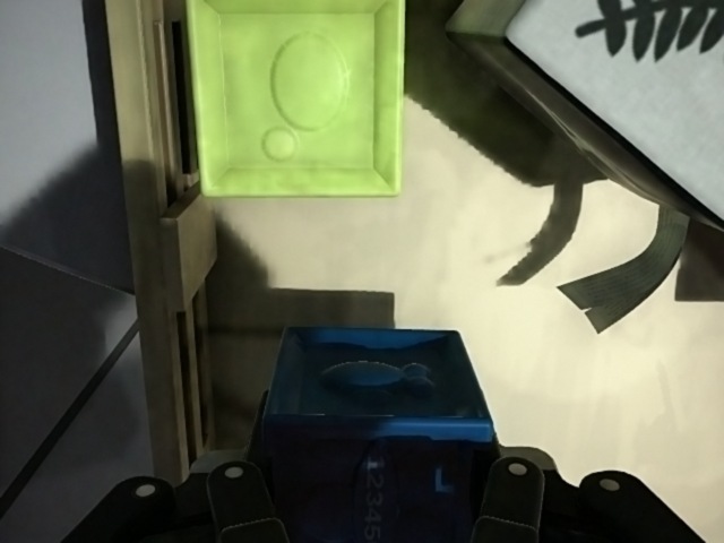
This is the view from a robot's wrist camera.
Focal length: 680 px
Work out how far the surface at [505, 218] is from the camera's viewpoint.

238 mm.

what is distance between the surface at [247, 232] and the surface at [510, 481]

132 mm.

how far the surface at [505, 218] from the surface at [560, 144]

31 mm.

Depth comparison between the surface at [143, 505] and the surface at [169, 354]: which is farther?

The surface at [169, 354].

